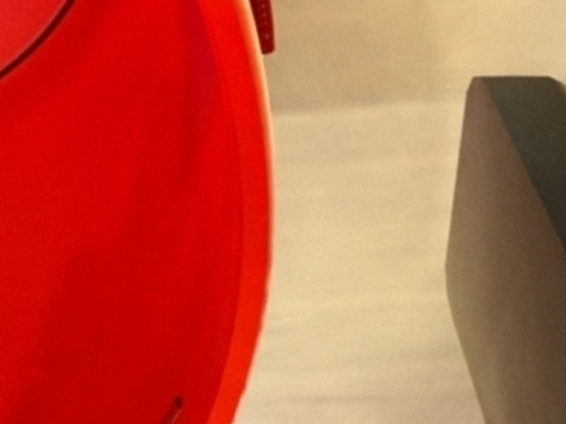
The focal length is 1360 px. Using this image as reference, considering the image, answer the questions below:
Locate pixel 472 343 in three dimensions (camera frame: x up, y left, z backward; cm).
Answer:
(-1.0, -1.4, -10.3)

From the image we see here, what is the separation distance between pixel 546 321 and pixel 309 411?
0.137 meters

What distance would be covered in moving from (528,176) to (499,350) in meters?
0.014

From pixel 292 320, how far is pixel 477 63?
0.167 feet

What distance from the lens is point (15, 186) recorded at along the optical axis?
0.174 metres

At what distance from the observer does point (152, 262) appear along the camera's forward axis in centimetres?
14.4

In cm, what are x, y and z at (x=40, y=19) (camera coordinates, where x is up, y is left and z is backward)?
(2.6, 3.2, -17.8)

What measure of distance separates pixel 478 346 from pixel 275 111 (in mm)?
90

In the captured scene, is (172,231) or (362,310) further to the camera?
(362,310)

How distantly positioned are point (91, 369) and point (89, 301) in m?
0.010

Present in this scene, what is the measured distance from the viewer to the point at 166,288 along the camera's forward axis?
13.7cm

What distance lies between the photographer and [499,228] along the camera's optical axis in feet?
0.309

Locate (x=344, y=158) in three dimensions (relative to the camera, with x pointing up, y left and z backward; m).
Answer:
(0.008, -0.009, -0.191)

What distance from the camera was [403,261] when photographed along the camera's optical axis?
0.201 meters

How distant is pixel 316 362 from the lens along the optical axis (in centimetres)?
21.3

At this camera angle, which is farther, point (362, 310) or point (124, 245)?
point (362, 310)

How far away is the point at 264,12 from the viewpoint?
0.319 ft

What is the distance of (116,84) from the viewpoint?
16.5 centimetres

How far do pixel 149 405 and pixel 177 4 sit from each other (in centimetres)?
4.6

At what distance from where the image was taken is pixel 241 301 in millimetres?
101
